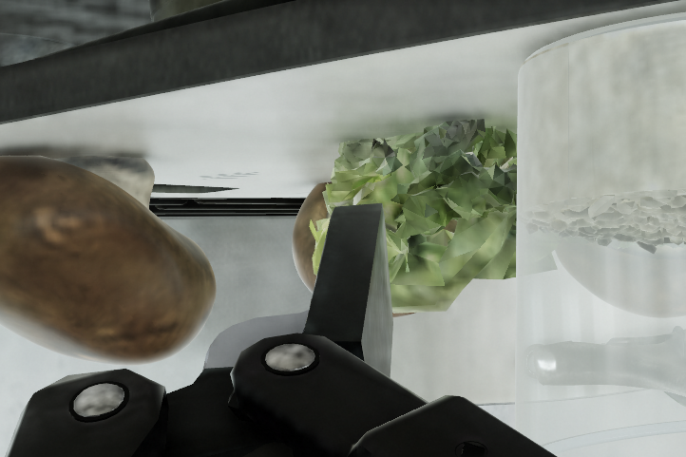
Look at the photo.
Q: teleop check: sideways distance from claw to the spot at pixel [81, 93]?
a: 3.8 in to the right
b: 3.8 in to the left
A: b: 3.8 in to the left
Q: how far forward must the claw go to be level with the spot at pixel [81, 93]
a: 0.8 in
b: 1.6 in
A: a: 0.8 in
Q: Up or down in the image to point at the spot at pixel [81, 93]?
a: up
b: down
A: a: up
